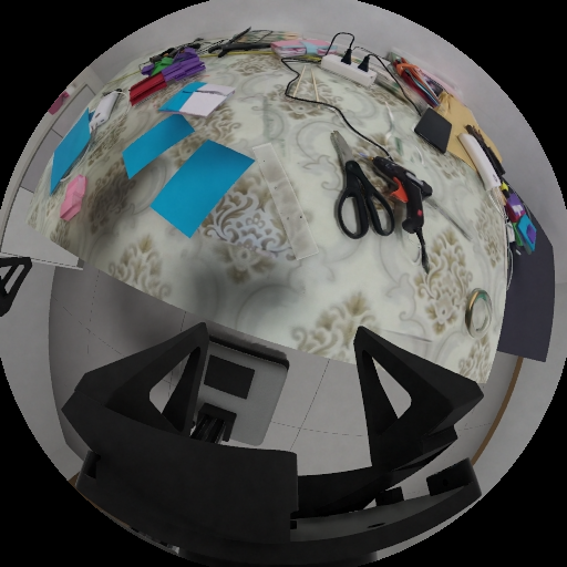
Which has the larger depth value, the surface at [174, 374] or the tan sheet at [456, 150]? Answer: surface at [174, 374]
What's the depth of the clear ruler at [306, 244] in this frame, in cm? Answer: 24.8
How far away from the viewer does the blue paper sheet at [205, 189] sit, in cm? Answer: 25.5
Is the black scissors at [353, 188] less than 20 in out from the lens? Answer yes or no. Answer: yes
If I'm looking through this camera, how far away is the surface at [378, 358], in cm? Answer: 8.3
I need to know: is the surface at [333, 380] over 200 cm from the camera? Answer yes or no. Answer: no
